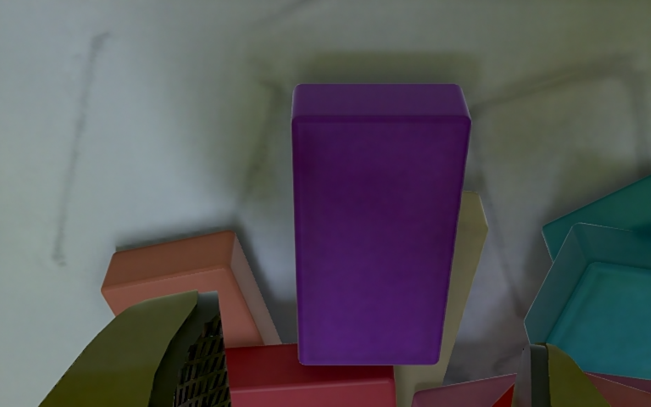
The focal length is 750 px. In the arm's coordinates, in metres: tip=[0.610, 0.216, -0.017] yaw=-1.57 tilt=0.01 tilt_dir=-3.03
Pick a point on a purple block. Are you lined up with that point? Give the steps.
Purple block: at (388, 234)
Where the gripper would land: (365, 261)
Offset right in the picture: about 0.004 m
Offset up in the picture: about 0.006 m
Picture right, in the arm's axes = (cos(yaw), sin(yaw)) = (cos(-1.57), sin(-1.57)) = (0.001, -1.000)
Picture up, in the arm's axes = (-sin(yaw), cos(yaw)) = (1.000, 0.001)
Move = offset right * picture right + offset up * picture up = 0.004 * (0.001, -1.000) + 0.006 * (1.000, 0.001) = (0.006, -0.004) m
New position = tip + move = (0.610, 0.216) + (0.006, -0.004) = (0.616, 0.212) m
Length of the move = sqrt(0.006^2 + (-0.004)^2) = 0.007 m
Lined up (within 0.02 m)? 0.007 < 0.02, so yes
